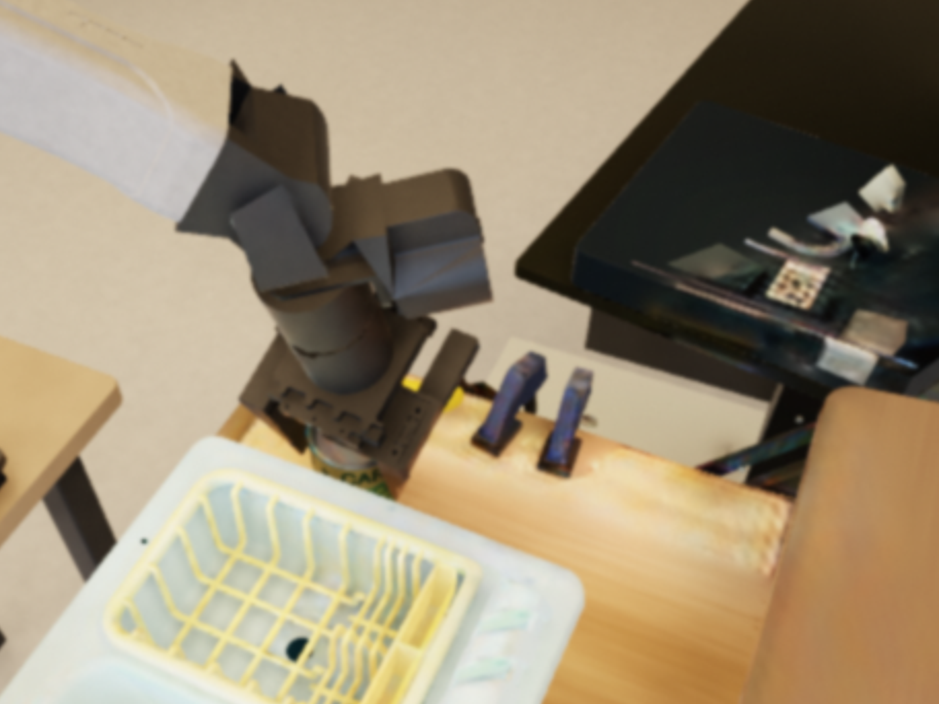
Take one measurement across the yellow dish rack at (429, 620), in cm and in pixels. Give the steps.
True size ≈ 18.3 cm
Edge pixels: (152, 540), (438, 672)
Apparent size = √((438 − 152)² + (672 − 540)²) = 315 px
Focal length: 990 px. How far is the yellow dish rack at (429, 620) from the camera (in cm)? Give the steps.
Depth = focal length × true size / apparent size = 990 × 18.3 / 315 = 57.5 cm
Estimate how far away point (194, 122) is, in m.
0.422
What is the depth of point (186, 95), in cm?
42.7
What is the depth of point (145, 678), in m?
0.533
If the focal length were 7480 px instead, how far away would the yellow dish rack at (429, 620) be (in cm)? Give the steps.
Depth = focal length × true size / apparent size = 7480 × 18.3 / 315 = 434.6 cm
